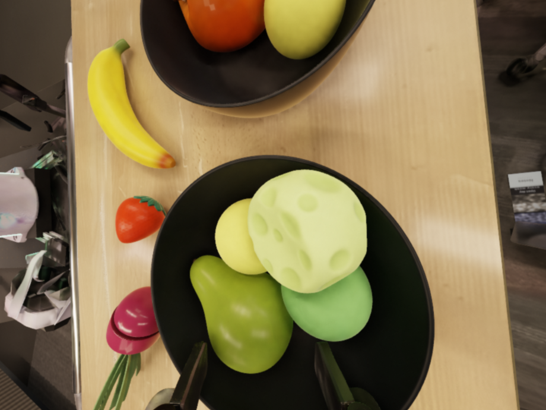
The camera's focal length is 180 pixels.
Query: What's the straight-line gap from fingertip to the red onion seen at (123, 363)?
A: 16.7 centimetres B: 55.8 centimetres C: 30.6 centimetres
Result: A
Query: Where's the yellow banana seen at (115, 98) relative to you, gripper frame, all three ways?
A: 16.1 centimetres to the right, 20.9 centimetres down and 7.9 centimetres forward B: 16.1 centimetres to the right, 20.9 centimetres up and 7.9 centimetres forward C: 16.1 centimetres to the left, 20.9 centimetres up and 7.9 centimetres forward D: 16.1 centimetres to the left, 20.9 centimetres down and 7.9 centimetres forward
Result: C
Query: Distance the end effector must still advance to come level with the red toy fruit seen at (137, 211)?
A: 4.8 centimetres B: 9.4 centimetres C: 2.4 centimetres
Result: A
Query: Compute the lateral displacement of the red toy fruit seen at (137, 211) from the center of the fingertips.
A: 11.8 centimetres to the right B: 11.8 centimetres to the left
Result: B
Query: Quick one: fingertip distance to the spot at (244, 50)?
A: 25.7 centimetres B: 5.5 centimetres C: 11.9 centimetres D: 2.6 centimetres
Result: A
Query: How much reach is still needed along the approach axis to get level with the spot at (116, 20)?
A: 26.9 centimetres B: 12.4 centimetres
Result: B
Query: From this vantage point, how far off is the spot at (82, 121)?
A: 11.0 centimetres B: 25.8 centimetres C: 16.9 centimetres
Result: B
Query: What is the two-direction offset between the gripper axis and the spot at (116, 20)?
A: 19.1 centimetres to the left and 33.3 centimetres down B: 19.1 centimetres to the right and 33.3 centimetres up C: 19.1 centimetres to the right and 33.3 centimetres down D: 19.1 centimetres to the left and 33.3 centimetres up
Result: D
